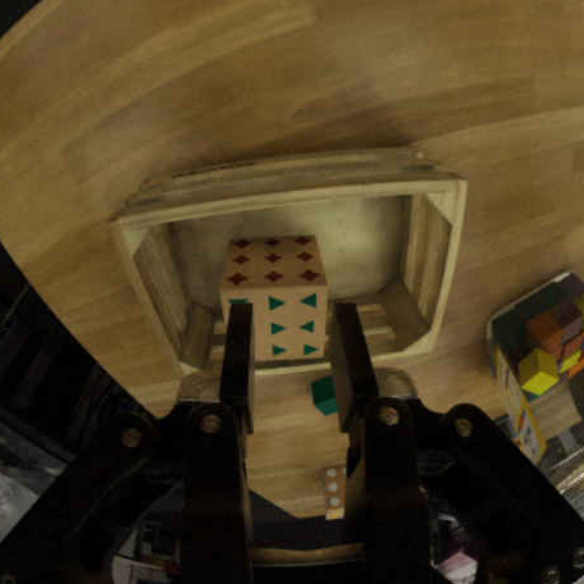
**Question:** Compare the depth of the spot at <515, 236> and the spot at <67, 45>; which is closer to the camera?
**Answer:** the spot at <67, 45>

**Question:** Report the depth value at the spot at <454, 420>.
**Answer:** roughly 0.07 meters

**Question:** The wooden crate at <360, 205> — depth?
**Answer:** roughly 0.19 meters

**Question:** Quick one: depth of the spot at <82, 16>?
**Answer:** roughly 0.10 meters

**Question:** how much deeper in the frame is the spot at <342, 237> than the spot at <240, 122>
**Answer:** roughly 0.04 meters

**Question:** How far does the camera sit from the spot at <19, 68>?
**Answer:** roughly 0.11 meters

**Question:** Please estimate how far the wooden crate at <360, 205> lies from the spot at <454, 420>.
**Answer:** roughly 0.15 meters

